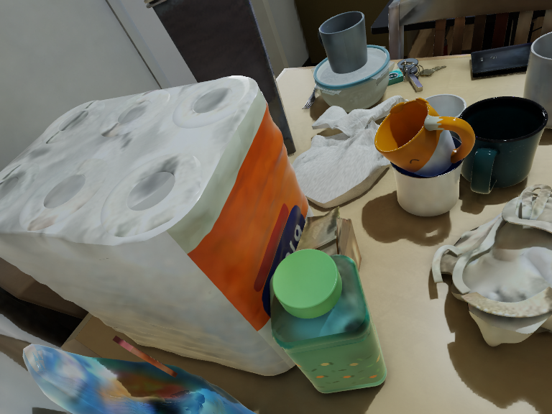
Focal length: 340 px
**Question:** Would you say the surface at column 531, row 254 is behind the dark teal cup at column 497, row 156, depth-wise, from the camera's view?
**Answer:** no

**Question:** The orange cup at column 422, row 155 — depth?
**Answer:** Roughly 17.2 inches from the viewpoint.

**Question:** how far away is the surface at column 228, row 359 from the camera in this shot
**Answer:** Its depth is about 16.5 inches.

